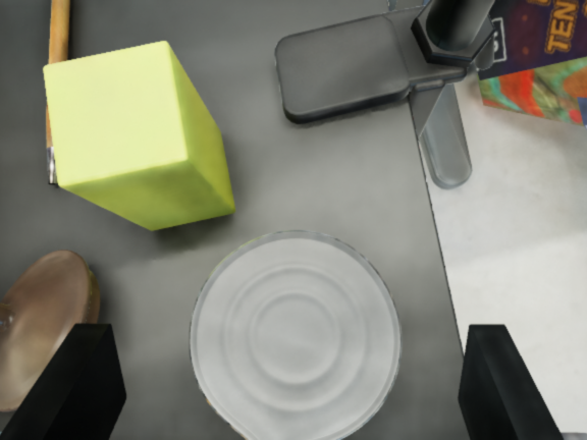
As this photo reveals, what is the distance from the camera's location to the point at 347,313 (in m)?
0.108

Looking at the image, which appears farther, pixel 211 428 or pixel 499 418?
pixel 211 428

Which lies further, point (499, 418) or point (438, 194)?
point (438, 194)

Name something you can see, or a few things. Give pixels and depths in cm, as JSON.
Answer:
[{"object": "grey cylinder", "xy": [281, 305], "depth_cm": 10.9}, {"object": "yellow block", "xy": [113, 124], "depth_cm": 12.0}]

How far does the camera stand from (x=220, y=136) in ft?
0.582

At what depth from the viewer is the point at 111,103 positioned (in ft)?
0.396

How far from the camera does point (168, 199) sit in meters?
0.144

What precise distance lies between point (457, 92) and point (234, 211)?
2.756 feet

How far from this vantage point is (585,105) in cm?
65.3

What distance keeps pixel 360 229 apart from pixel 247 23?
8.4cm

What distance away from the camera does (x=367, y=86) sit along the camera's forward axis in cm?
17.3

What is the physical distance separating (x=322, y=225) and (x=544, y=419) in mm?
101

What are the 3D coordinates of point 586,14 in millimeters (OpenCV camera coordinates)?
(342, -240, 602)

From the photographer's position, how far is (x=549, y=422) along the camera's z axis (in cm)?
8.2

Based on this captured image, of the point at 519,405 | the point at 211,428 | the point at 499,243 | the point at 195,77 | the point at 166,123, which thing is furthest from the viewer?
the point at 499,243

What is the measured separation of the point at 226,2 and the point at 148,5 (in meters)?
0.028

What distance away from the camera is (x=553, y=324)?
84.4cm

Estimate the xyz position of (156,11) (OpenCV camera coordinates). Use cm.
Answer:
(-4.9, -7.4, 19.2)
